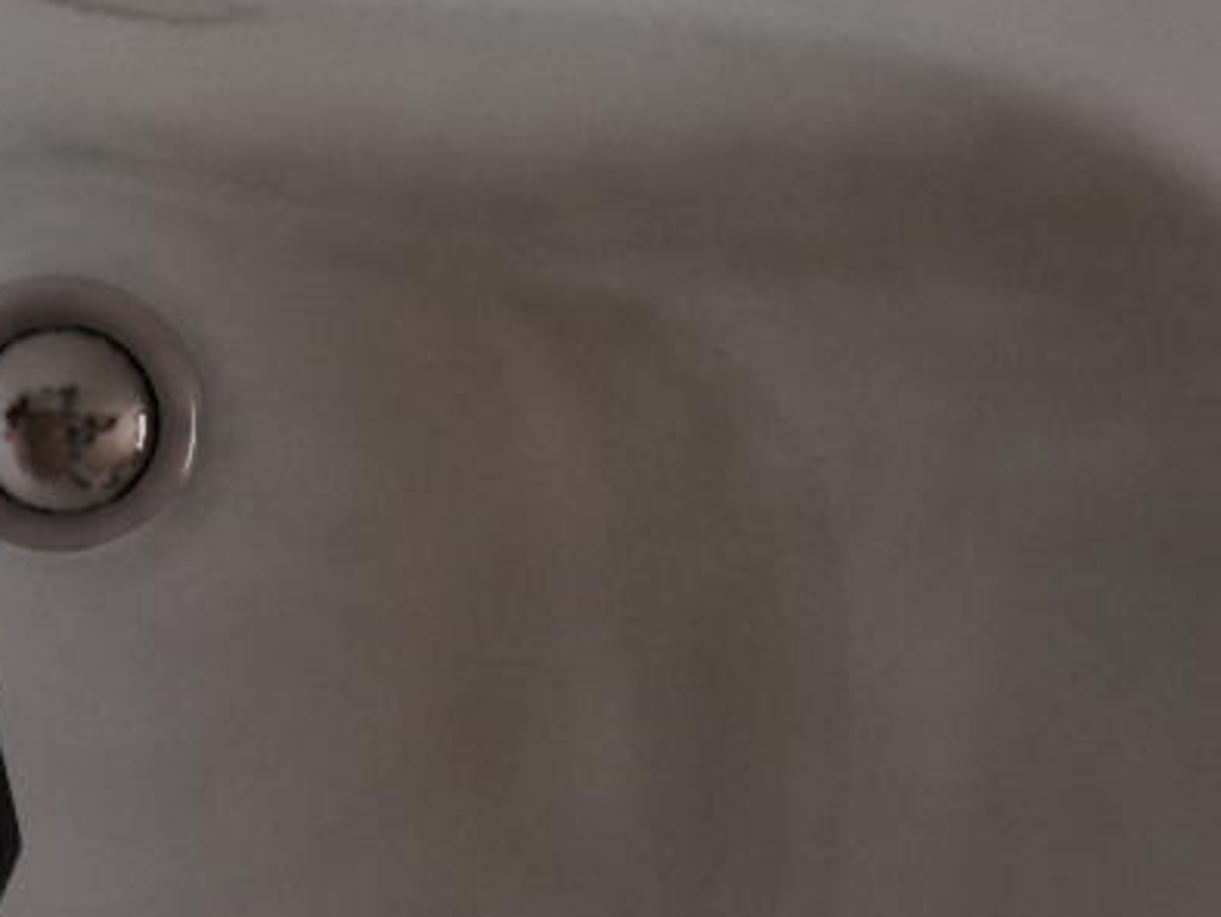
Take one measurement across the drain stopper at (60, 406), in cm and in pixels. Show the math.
Real size ≈ 3.6 cm
Opposite edges: (60, 325), (60, 514)
Size in the image = 514 − 325 = 189 px
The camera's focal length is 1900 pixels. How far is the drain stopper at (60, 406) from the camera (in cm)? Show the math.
Distance from the camera = focal length × real size / size in the image = 1900 × 3.6 / 189 = 36.2 cm
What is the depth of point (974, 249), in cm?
27.8
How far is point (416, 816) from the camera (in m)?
0.353
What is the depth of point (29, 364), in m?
0.356
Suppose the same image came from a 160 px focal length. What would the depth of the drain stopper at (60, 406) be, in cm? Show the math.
Distance from the camera = focal length × real size / size in the image = 160 × 3.6 / 189 = 3.0 cm
